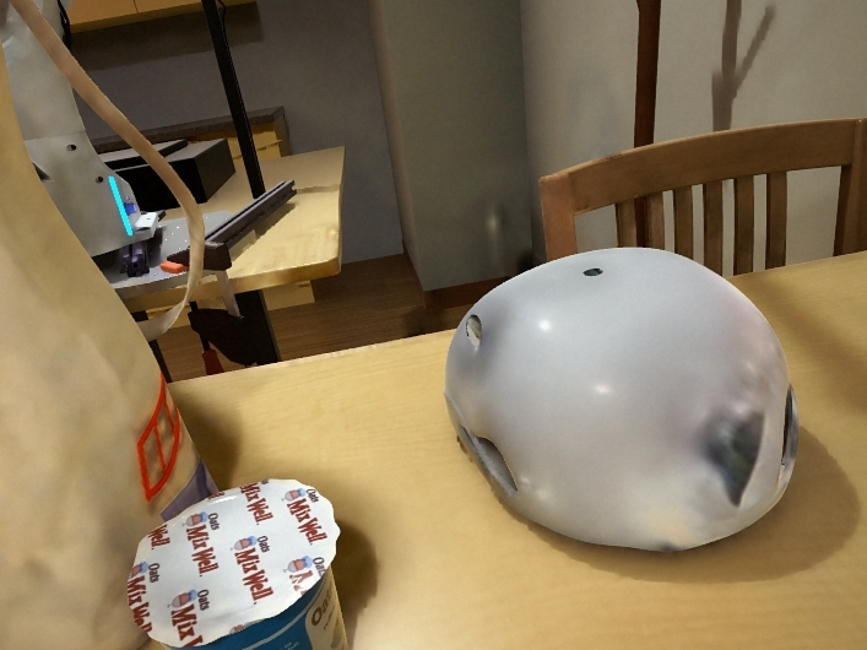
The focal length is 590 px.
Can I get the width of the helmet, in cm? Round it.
about 20 cm
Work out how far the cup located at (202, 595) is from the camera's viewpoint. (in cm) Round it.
about 25 cm
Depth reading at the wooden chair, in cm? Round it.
about 81 cm
